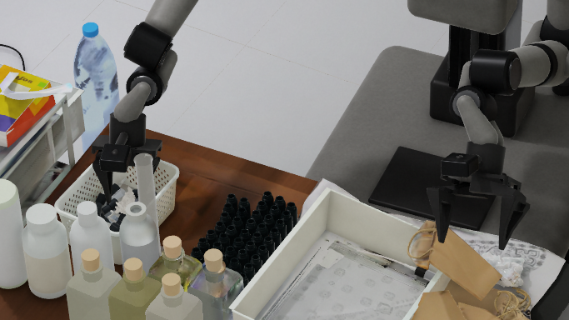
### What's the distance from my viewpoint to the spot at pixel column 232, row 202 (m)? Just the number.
3.38

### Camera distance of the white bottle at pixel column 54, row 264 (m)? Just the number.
3.26

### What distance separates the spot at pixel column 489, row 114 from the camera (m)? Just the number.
3.08

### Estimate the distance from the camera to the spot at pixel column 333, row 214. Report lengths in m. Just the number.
3.35

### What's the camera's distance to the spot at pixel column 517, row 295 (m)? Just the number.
3.27

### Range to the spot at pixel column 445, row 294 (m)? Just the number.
3.17

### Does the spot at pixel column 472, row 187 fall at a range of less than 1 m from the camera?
No

